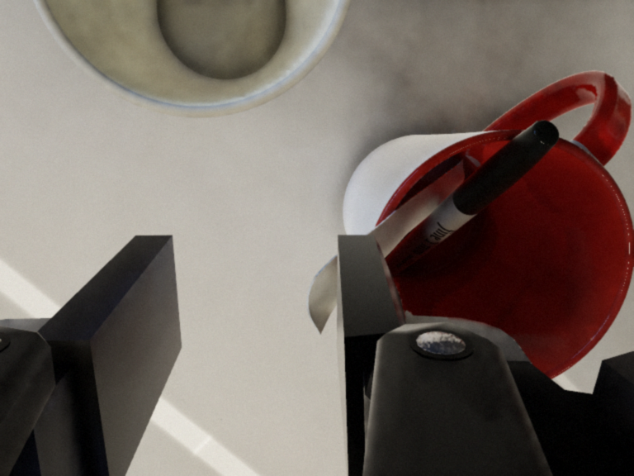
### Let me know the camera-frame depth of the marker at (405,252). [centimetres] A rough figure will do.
25 centimeters

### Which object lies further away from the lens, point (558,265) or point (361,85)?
point (361,85)

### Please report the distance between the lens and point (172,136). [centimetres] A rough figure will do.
27 centimeters

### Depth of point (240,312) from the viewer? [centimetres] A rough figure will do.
29 centimeters

